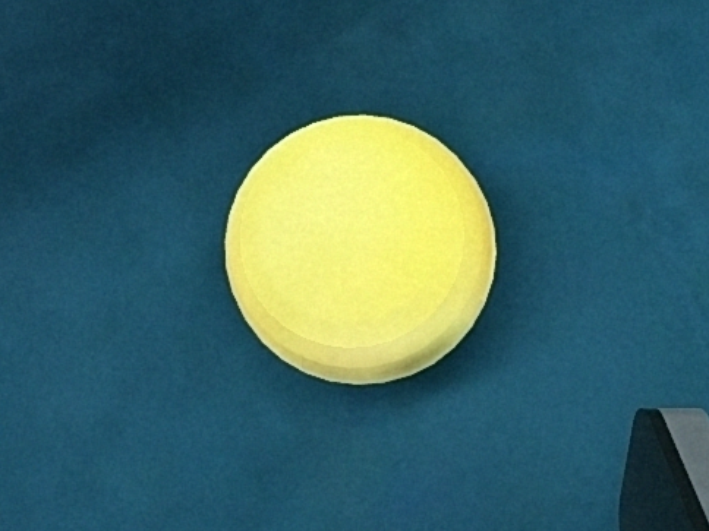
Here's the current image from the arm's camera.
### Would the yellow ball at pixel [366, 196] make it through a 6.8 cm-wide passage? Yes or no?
Yes.

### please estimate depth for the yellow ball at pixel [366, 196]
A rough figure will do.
11 cm.

